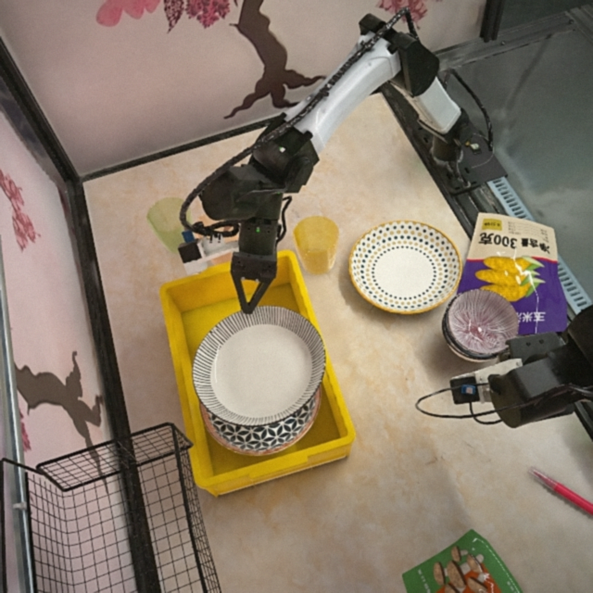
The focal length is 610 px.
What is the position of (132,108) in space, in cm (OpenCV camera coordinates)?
(-35.5, -40.5, 131.1)

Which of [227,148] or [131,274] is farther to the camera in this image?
[227,148]

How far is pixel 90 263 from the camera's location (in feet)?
4.054

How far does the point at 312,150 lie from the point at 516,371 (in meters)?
0.421

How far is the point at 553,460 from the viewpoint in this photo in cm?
94.9

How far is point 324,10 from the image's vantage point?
1.264 meters

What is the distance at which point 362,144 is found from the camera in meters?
1.318

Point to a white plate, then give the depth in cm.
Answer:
(280, 378), 91.6 cm

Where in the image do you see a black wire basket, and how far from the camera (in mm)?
[195, 551], 528 mm

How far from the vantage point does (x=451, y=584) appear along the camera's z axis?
86.5cm

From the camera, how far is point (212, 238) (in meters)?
0.917

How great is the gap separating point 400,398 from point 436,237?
0.323 metres

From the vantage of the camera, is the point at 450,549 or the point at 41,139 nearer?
the point at 450,549

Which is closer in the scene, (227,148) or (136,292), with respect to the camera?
(136,292)

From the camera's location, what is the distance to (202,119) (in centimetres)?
139.4

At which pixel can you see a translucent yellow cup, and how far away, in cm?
(311, 236), 115.8 cm

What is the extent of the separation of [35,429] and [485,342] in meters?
0.700

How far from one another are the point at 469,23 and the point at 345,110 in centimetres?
75.0

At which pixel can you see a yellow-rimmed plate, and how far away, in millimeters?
[422,259], 1146 millimeters

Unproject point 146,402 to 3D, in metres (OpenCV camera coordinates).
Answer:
(-0.260, 0.184, 1.055)

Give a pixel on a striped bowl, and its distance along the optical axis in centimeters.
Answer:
(473, 327), 102.9 centimeters

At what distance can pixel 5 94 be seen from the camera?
1.195 m
